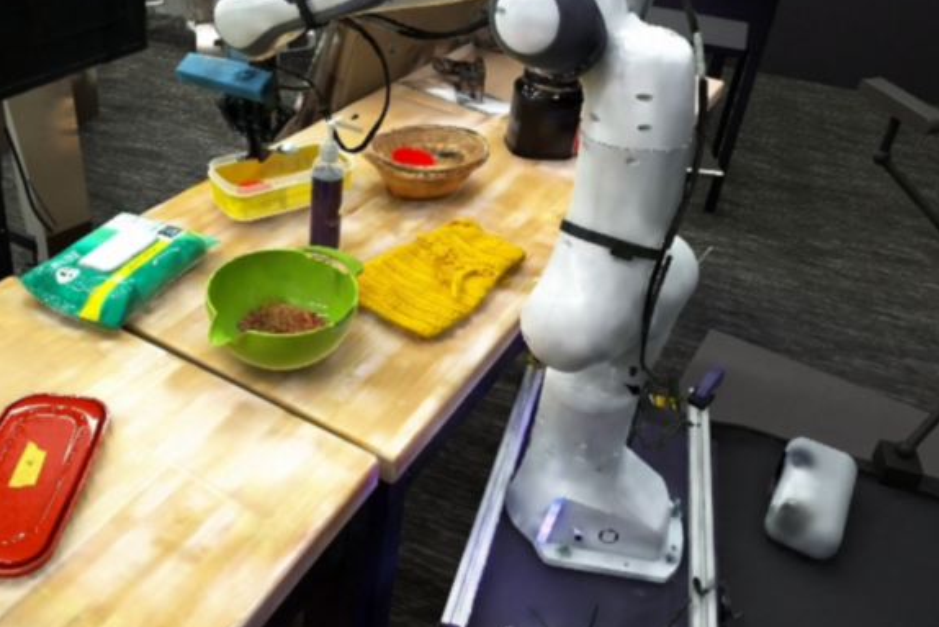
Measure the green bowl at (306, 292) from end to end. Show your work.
True size ≈ 17.9 cm
Edges: (206, 307), (356, 307)
Size in the image = 356 − 206 = 150 px
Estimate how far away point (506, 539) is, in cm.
110.7
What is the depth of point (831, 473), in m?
1.186
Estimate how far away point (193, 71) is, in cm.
118.6
